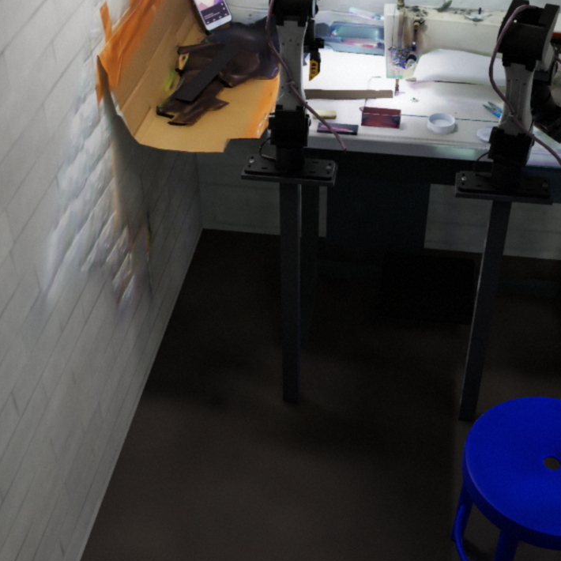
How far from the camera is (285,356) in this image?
2476mm

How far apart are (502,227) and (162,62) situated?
95.6cm

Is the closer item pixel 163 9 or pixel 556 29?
pixel 556 29

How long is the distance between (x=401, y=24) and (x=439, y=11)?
0.362 ft

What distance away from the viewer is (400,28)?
2184 millimetres

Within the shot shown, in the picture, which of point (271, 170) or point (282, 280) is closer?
point (271, 170)

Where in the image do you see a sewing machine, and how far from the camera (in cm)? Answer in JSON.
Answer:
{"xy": [415, 32], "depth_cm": 221.2}

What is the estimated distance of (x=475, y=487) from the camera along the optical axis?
1849 millimetres

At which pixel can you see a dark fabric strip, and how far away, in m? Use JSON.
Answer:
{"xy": [205, 77], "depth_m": 2.366}

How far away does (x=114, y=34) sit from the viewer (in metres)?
2.083

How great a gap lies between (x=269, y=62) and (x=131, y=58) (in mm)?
430

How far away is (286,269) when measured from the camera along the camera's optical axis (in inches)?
89.65

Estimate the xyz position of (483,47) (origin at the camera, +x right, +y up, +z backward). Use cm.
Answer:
(48.6, 55.8, -219.7)

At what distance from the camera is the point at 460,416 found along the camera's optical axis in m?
2.518

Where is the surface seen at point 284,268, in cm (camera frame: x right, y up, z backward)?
(0.9, 3.0, -227.5)

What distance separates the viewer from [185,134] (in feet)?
7.261

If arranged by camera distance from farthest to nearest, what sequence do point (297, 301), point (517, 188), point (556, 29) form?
point (297, 301) > point (556, 29) > point (517, 188)

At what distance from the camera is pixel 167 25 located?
243.2 cm

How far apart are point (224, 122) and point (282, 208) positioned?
0.275m
